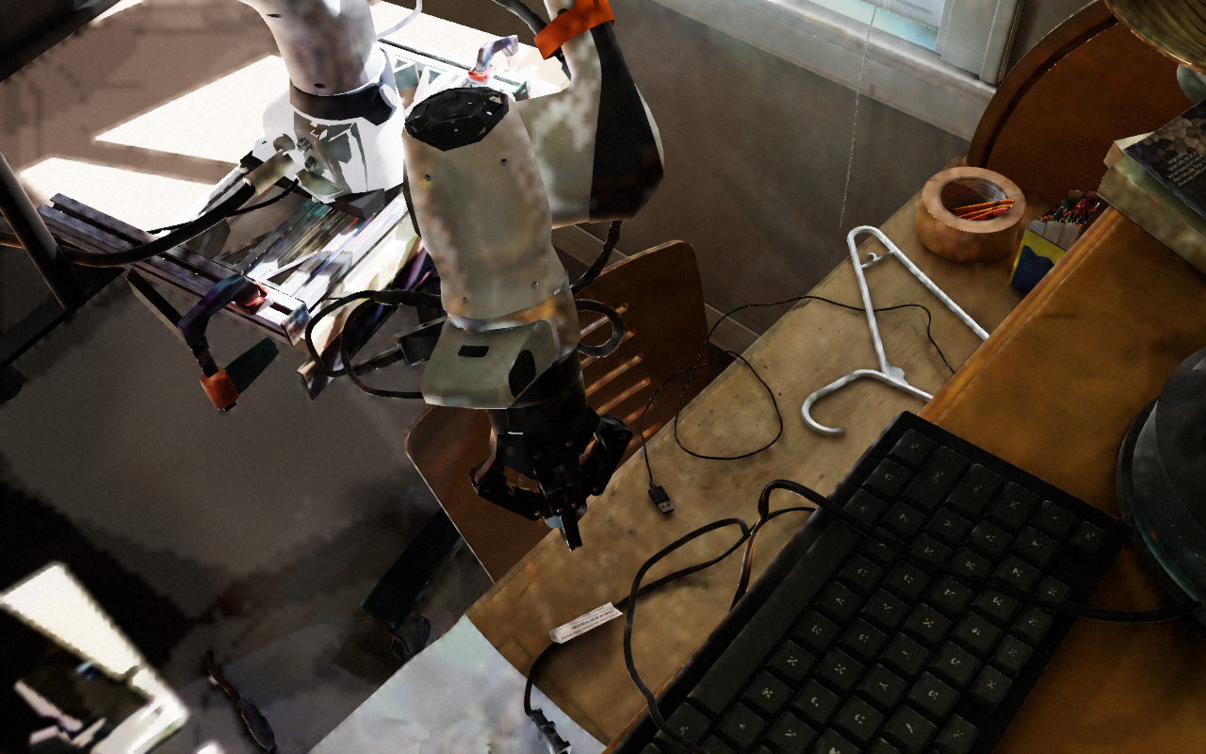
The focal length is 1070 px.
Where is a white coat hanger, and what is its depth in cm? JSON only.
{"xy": [893, 379], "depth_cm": 114.6}
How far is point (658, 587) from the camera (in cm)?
101.2
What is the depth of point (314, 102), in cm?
123.3
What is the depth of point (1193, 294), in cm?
64.5
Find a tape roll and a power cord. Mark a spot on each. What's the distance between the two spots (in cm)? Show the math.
Tape roll: pixel (993, 245), depth ≈ 124.0 cm
Power cord: pixel (1121, 616), depth ≈ 48.7 cm
Offset across the image ≈ 33.8 cm
Depth offset = 124.0 - 48.7 = 75.3 cm
Distance = √(offset across the image² + depth offset²) = √(33.8² + 75.3²) = 82.5 cm
